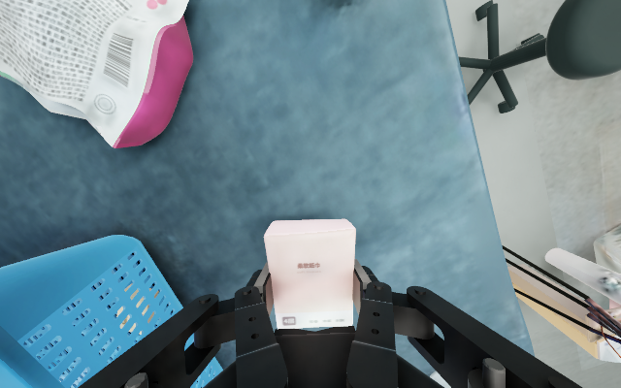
> Give me the depth of the pale pink box seen at column 316, row 281. (in metres) A rough figure will do. Leave out the unit.
0.13
> How far into the scene is the spot at pixel column 205, row 255, counting from the camera in metres? A rough figure will do. Leave out the unit.
0.18
> In terms of distance from the camera, does the spot at pixel column 11, row 44 exceed the spot at pixel column 19, row 114?
no
> The spot at pixel column 205, row 255 is how far from the pale pink box seen at column 316, row 281 in metres? A rough figure will do. Leave out the unit.
0.11
> What's the distance to the spot at pixel column 263, row 8 from the camera position in metres? A rough figure will do. Leave out the unit.
0.13
> How far is the spot at pixel column 339, row 216 from me, looking through this camera in metres? A rough figure will do. Leave out the unit.
0.17
> what's the real distance the spot at pixel column 263, row 8 to the spot at pixel column 297, row 282
(in metres) A rough figure will do. Leave out the unit.
0.18
